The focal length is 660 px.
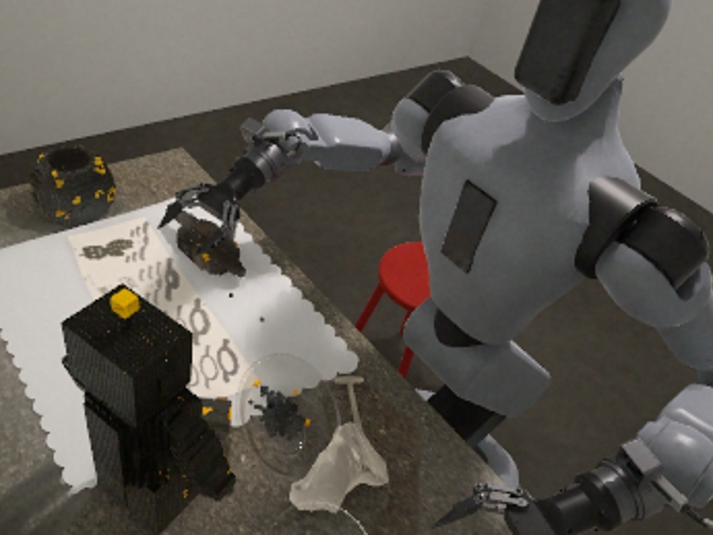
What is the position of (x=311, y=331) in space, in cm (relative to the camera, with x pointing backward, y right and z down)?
(-130.1, -9.0, 12.6)

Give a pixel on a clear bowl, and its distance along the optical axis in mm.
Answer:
(306, 393), 1171 mm

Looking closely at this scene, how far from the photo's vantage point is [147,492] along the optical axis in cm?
87.7

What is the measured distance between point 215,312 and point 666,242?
0.793m

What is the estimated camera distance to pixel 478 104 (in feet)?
3.389

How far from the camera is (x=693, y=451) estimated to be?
0.788m

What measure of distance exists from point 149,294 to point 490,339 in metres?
0.657

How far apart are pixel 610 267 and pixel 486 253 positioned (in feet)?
0.557

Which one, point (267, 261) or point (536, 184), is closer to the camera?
point (536, 184)

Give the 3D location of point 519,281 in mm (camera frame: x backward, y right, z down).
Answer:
(-983, 234, 21)

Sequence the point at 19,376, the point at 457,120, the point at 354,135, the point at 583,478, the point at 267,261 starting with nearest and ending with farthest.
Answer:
the point at 583,478, the point at 457,120, the point at 19,376, the point at 354,135, the point at 267,261

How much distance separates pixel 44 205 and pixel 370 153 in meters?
0.701

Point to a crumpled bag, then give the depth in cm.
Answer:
(364,465), 104.3 cm

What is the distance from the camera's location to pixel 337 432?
1.075 metres

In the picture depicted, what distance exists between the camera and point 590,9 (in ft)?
2.573

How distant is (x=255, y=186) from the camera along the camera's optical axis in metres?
1.177

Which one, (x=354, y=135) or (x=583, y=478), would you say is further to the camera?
(x=354, y=135)

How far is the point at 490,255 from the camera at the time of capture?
3.243 ft

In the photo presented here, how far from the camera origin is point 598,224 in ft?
2.951
